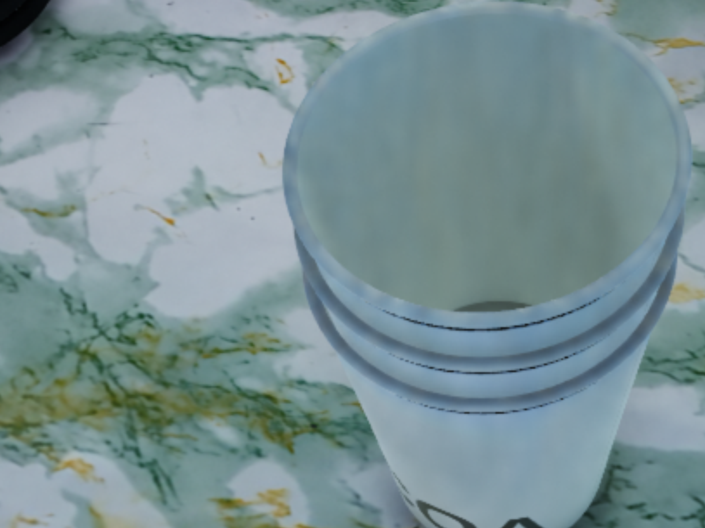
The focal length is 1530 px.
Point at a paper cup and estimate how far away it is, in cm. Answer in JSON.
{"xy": [433, 116], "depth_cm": 37.4}
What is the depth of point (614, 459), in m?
0.45
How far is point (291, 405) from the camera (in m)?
0.47
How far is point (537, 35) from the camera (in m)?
0.35
